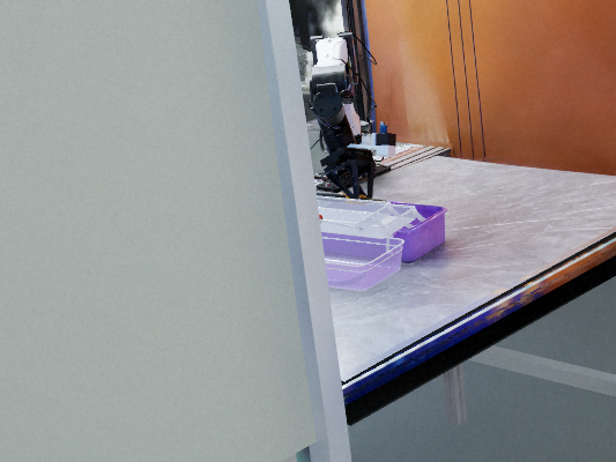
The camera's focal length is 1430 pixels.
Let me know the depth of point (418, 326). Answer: Approximately 8.2 ft.
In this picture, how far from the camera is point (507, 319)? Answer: I'd say 8.7 ft.
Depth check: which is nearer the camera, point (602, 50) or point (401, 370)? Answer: Point (401, 370) is closer.
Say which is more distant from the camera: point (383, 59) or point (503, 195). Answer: Point (383, 59) is more distant.
